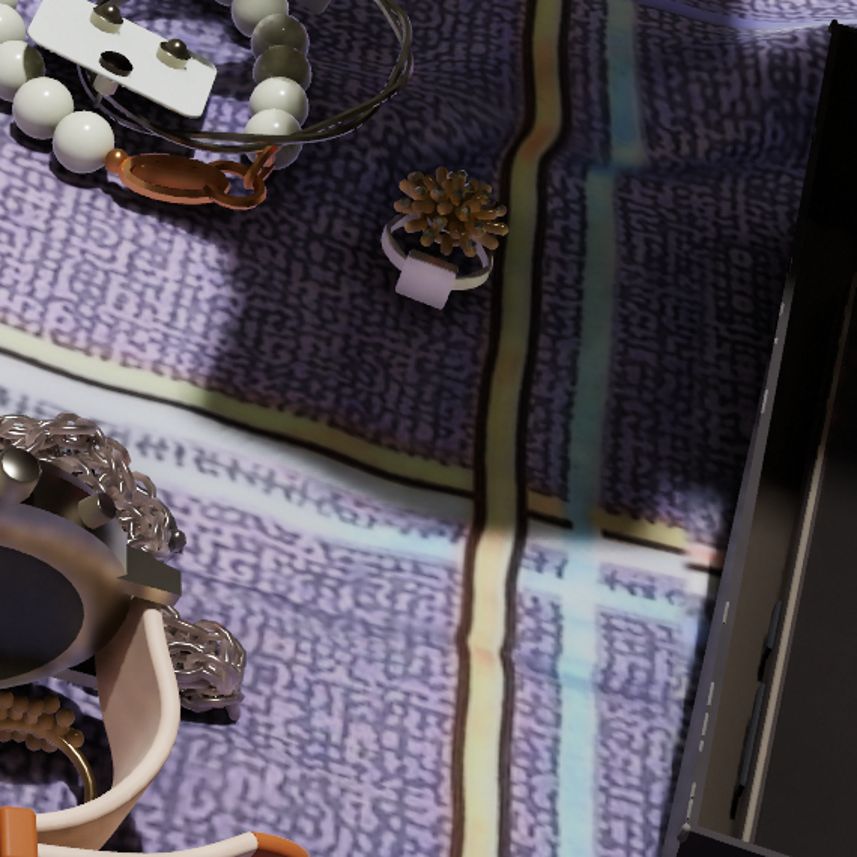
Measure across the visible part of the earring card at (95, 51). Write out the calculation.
True span ≈ 3.0 cm
Opposite edges: (33, 18), (204, 109)
Span in the image = sqrt((204 - 33)^2 + (109 - 18)^2) = 194 px
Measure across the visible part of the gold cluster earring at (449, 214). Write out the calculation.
True span ≈ 1.2 cm
Opposite edges: (433, 243), (469, 180)
Span in the image = sqrt((469 - 433)^2 + (243 - 180)^2) = 73 px
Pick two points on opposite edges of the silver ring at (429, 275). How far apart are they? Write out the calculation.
True span ≈ 1.7 cm
Opposite edges: (382, 244), (481, 284)
Span in the image = sqrt((481 - 382)^2 + (284 - 244)^2) = 107 px
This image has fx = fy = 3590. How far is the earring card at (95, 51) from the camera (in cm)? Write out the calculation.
Depth = focal length * true span / span in the image = 3590 * 3.0 / 194 = 55.5 cm
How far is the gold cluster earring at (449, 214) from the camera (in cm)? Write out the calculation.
Depth = focal length * true span / span in the image = 3590 * 1.2 / 73 = 59.0 cm
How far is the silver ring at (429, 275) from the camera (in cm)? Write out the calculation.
Depth = focal length * true span / span in the image = 3590 * 1.7 / 107 = 57.0 cm
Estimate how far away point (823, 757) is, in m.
0.468
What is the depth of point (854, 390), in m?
0.538
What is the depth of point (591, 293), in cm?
56.8
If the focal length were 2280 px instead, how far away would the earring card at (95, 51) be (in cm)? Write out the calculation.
Depth = focal length * true span / span in the image = 2280 * 3.0 / 194 = 35.3 cm
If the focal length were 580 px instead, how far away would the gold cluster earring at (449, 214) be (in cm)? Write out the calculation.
Depth = focal length * true span / span in the image = 580 * 1.2 / 73 = 9.5 cm
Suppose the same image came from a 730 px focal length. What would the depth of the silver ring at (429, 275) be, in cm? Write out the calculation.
Depth = focal length * true span / span in the image = 730 * 1.7 / 107 = 11.6 cm
